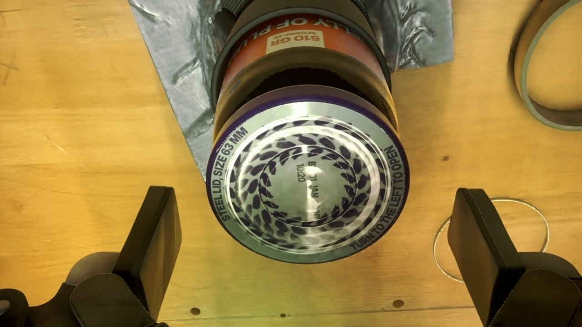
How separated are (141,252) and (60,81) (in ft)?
0.668

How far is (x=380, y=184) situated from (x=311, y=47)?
0.173ft

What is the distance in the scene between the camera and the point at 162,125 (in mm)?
301

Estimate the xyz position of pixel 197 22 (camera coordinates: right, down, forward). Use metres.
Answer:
(-0.051, -0.076, 0.266)

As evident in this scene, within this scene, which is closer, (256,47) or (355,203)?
(355,203)

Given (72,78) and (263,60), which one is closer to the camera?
(263,60)

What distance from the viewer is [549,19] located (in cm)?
24.3

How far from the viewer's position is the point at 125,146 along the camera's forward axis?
1.014 ft

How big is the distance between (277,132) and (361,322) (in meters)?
0.288

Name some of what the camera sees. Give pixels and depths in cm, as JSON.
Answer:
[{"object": "thin ring", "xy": [545, 245], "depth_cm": 34.6}, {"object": "tape roll", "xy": [535, 21], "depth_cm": 25.4}]

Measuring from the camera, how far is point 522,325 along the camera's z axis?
0.326 feet

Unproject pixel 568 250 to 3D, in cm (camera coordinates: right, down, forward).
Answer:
(19.9, 6.2, 35.3)

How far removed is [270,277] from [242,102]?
0.761 ft

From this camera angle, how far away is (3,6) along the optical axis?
263mm

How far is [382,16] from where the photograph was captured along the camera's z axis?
259 millimetres

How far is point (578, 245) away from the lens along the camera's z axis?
35.1cm

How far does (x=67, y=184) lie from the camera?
324mm

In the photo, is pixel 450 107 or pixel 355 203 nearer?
pixel 355 203
